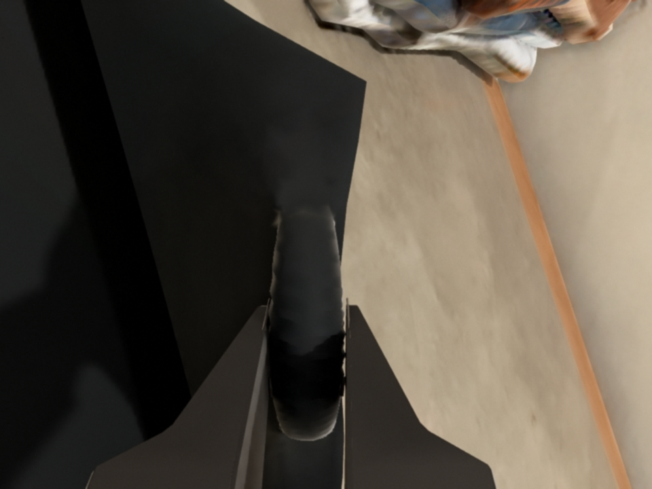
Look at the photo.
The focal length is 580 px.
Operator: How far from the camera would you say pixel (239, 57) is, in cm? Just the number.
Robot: 10.2
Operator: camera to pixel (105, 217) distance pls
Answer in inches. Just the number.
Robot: 6.0
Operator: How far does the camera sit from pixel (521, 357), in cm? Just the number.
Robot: 33.5
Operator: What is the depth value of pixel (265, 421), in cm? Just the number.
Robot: 7.3
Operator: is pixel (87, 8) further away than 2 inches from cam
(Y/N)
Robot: Y
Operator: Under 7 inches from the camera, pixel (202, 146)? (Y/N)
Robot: Y
